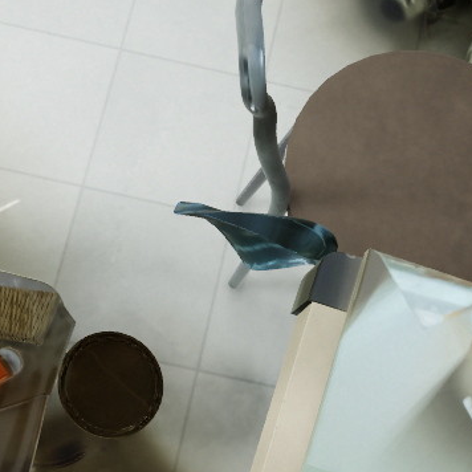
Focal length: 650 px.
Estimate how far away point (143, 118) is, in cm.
131.1
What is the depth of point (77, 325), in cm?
122.8
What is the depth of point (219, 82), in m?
1.33
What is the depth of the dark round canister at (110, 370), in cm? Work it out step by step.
Real span ~ 16.6 cm
Endpoints: (110, 331), (110, 438)
Span in pixels = 438 - 331 = 107 px
Distance from the camera = focal length * real span / span in pixels = 650 * 16.6 / 107 = 100.8 cm
